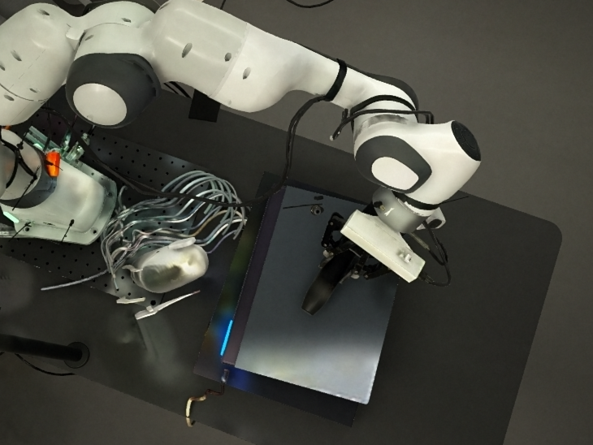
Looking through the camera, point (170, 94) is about 1.52 metres away.
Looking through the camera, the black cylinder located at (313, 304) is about 1.22 metres away.
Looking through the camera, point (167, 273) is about 1.33 metres away.
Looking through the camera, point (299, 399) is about 1.28 metres away.
